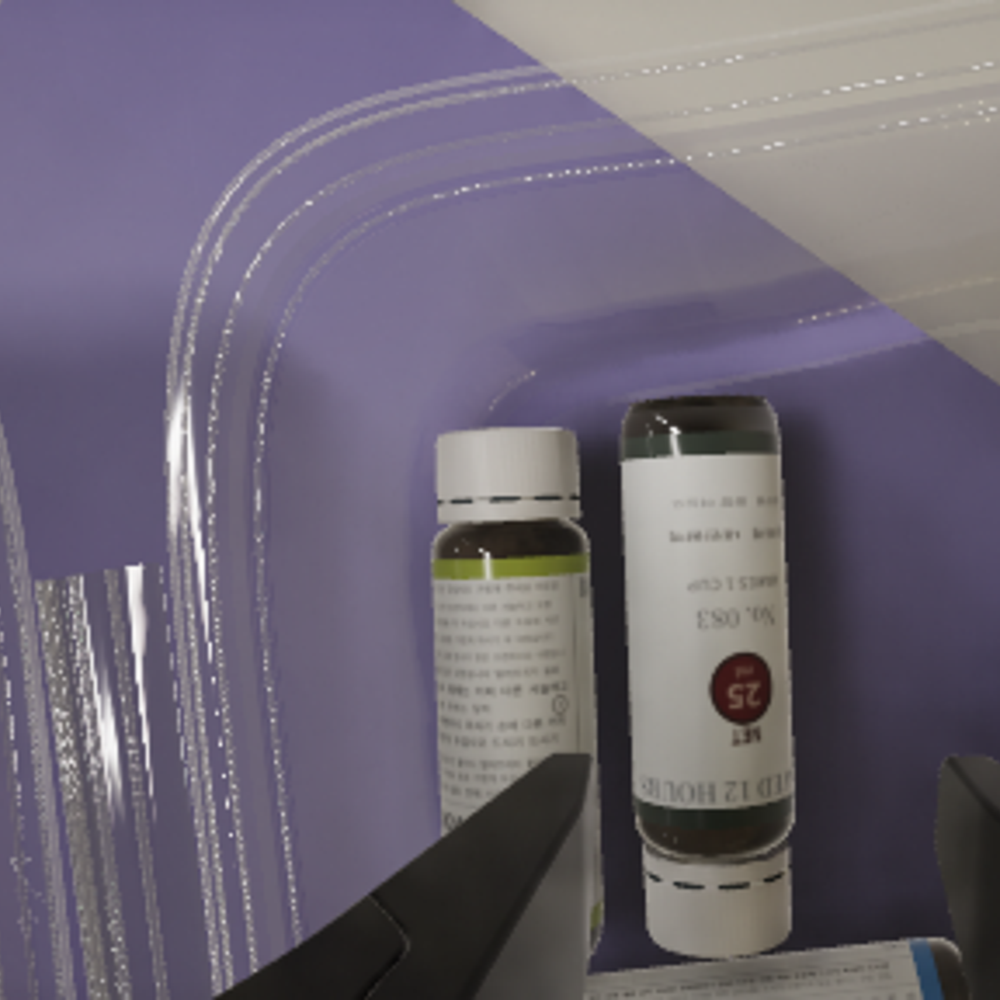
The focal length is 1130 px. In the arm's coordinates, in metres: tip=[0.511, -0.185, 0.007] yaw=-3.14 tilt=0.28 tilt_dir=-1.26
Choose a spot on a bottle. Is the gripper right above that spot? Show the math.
Bottle: pixel (706, 703)
Spot straight below the gripper: (762, 712)
Offset right in the image ≈ -0.008 m
Offset up in the image ≈ 0.001 m
Image right, in the arm's axes = (cos(yaw), sin(yaw)) = (cos(-3.14), sin(-3.14)) = (-1.000, -0.002)
Image up, in the arm's axes = (-sin(yaw), cos(yaw)) = (0.002, -1.000)
Move = offset right * image right + offset up * image up = -0.008 * (-1.000, -0.002) + 0.001 * (0.002, -1.000) = (0.008, -0.001) m
Goal = tip + move = (0.511, -0.185) + (0.008, -0.001) = (0.519, -0.186) m
Length of the move = sqrt(0.008^2 + (-0.001)^2) = 0.008 m
Lined up (within 0.02 m)? 0.008 < 0.02, so yes
